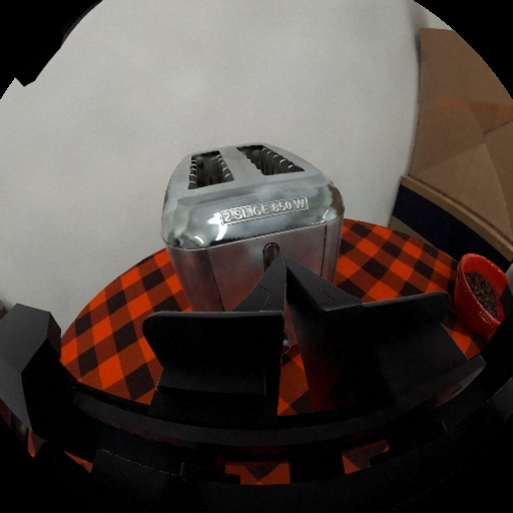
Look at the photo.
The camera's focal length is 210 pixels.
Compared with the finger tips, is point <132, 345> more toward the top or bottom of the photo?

Point <132, 345> is nearer the bottom of the photo than the finger tips.

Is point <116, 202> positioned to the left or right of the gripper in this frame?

Hmm, left.

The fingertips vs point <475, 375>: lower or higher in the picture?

The fingertips are higher in the picture.

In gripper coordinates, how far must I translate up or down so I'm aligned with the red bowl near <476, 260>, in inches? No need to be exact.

Move 2 inches down.

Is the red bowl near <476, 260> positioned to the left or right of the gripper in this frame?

Hmm, right.

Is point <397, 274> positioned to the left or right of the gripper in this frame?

Hmm, right.

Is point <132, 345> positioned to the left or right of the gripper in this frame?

Hmm, left.

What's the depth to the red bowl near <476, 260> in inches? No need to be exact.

The depth is 9 inches.

